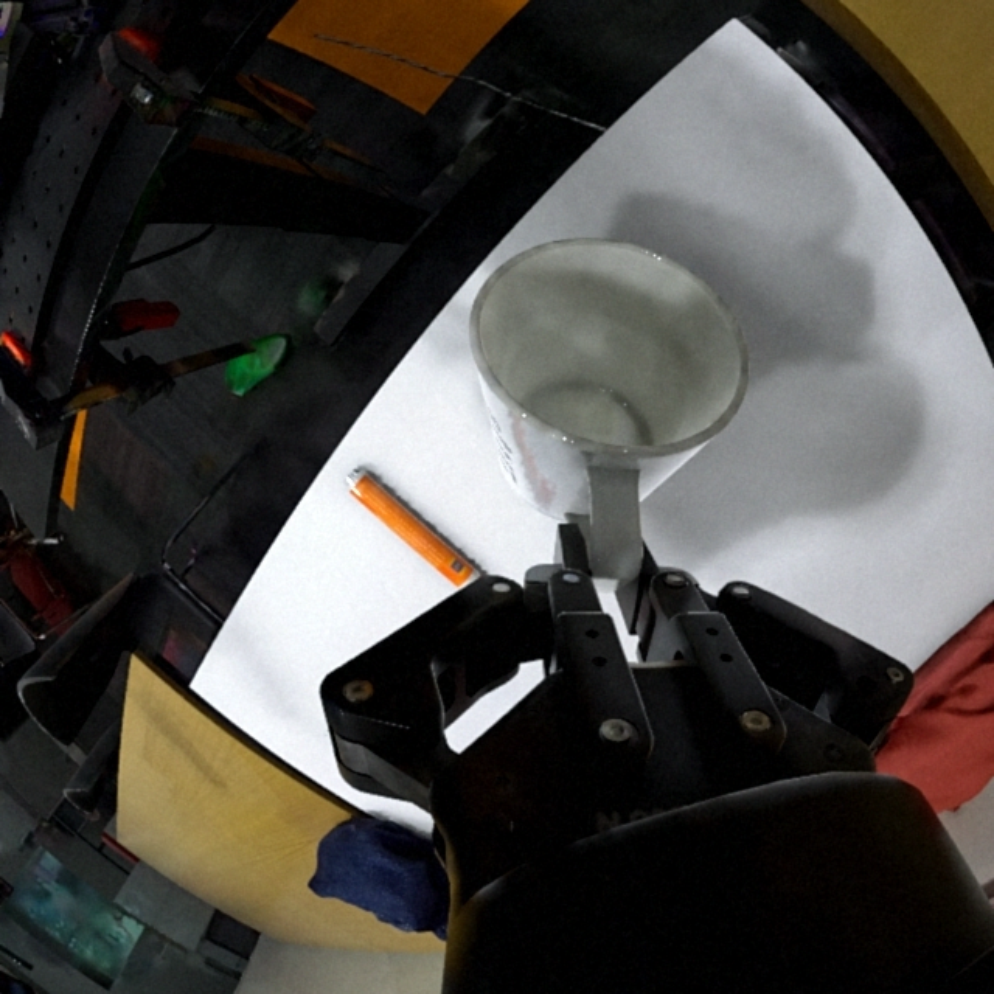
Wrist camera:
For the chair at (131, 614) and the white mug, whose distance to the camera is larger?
That's the chair.
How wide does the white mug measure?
I'd estimate 7.9 centimetres.
